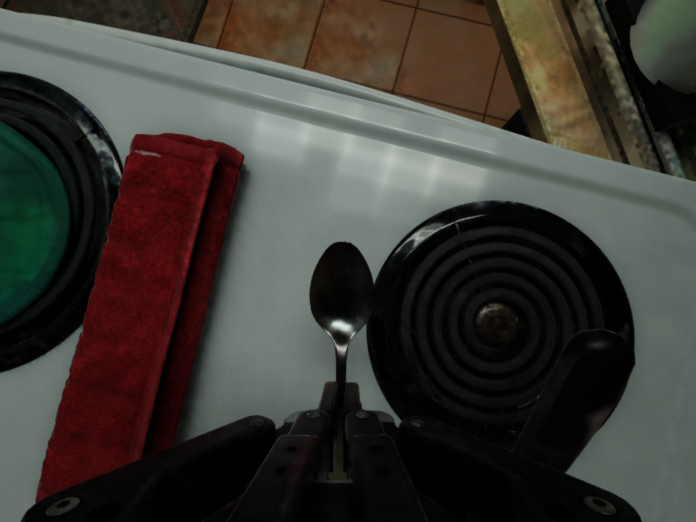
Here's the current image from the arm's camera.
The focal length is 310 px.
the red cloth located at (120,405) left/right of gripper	left
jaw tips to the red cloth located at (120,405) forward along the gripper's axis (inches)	2.2
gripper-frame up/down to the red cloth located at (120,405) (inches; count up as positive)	-0.8
